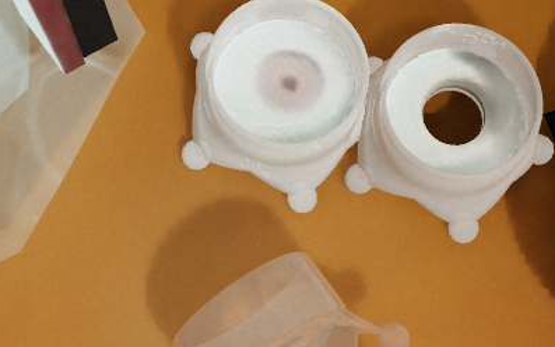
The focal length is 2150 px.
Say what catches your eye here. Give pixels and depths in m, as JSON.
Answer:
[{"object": "upturned white cap", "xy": [495, 80], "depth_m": 0.519}]

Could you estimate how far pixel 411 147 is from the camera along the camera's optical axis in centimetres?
51.3

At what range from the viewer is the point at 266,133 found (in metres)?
0.511

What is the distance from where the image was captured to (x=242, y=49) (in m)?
0.517

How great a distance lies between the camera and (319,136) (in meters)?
0.512

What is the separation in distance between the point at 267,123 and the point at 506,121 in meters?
0.057

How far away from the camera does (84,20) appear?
0.396 metres

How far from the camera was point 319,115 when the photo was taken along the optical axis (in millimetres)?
514

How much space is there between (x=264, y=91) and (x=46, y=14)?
0.131 m

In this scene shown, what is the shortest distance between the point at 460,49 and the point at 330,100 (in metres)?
0.034

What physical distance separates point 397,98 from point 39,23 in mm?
145

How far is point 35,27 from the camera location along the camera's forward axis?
0.401 metres

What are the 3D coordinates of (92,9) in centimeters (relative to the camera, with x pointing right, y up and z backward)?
(-3.4, 3.0, -39.5)

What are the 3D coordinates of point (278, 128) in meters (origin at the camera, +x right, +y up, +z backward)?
(0.000, 0.011, -0.512)

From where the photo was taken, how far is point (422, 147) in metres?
0.513
